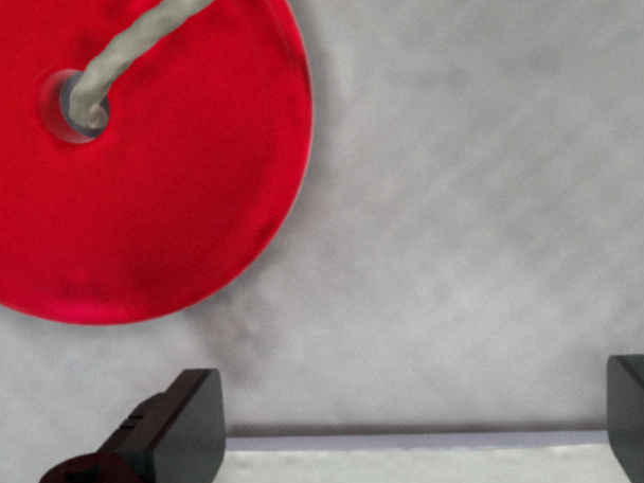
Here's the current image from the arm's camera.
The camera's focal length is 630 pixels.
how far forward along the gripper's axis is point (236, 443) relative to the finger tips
7 millimetres
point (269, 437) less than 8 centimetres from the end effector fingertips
yes
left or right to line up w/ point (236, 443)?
left
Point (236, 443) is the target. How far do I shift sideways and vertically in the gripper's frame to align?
43 millimetres left, 17 millimetres down
